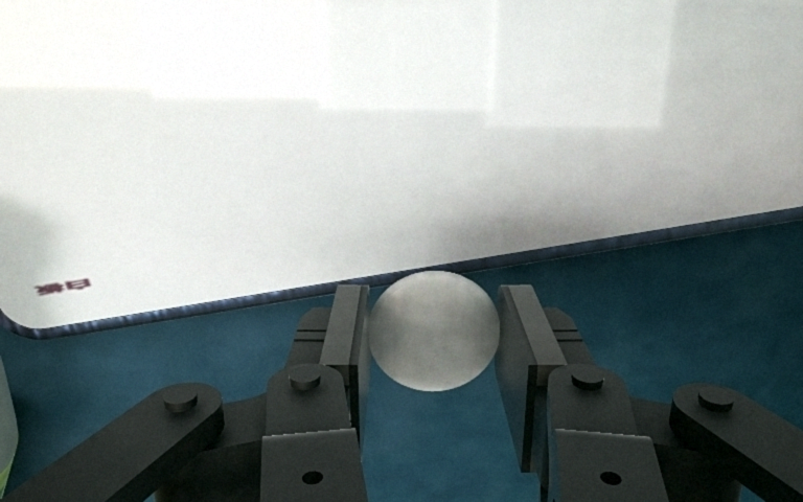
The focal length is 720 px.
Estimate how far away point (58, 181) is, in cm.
19.7
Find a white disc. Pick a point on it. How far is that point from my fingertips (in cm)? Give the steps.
Where the fingertips would meet: at (434, 338), depth ≈ 15.4 cm
White disc: at (433, 355), depth ≈ 15.3 cm
Ahead = object depth − fingertip depth = 15.3 − 15.4 = -0.1 cm
Right of the fingertips ≈ 0.0 cm
Down from the fingertips ≈ 0.3 cm
Total distance = √(ahead² + right² + down²) = √((-0.1)² + 0.0² + 0.3²) = 0.3 cm
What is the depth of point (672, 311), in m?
0.212
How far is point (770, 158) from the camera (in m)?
0.189
